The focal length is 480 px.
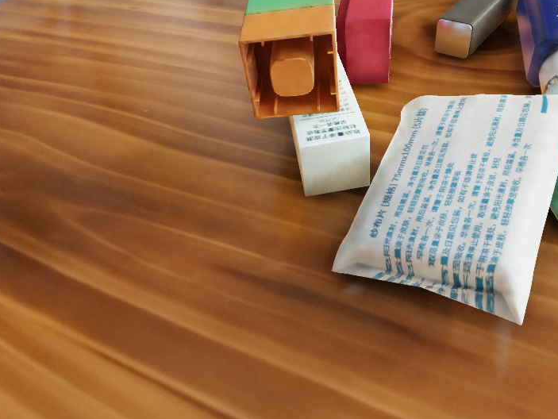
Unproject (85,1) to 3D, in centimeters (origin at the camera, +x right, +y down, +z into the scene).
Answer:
(-14.1, -15.1, 34.8)

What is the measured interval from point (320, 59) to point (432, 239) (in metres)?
0.084

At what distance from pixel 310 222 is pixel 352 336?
0.047 m

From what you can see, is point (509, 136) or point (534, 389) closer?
point (534, 389)

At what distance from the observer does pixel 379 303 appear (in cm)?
14.9

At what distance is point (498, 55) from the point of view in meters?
0.231

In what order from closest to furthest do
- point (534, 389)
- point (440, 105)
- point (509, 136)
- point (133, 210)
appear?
point (534, 389) → point (509, 136) → point (440, 105) → point (133, 210)

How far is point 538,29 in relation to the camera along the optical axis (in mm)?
203

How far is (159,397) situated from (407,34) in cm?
21.4

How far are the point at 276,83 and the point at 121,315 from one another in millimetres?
95

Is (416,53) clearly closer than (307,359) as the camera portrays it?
No

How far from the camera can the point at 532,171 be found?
0.137m

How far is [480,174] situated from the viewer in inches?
5.58

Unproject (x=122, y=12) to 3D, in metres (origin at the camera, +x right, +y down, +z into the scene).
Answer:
(-0.106, -0.134, 0.326)

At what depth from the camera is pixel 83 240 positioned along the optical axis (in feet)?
0.604

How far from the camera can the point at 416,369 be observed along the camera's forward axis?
13.3 centimetres

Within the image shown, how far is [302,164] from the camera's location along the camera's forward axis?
17.1 cm
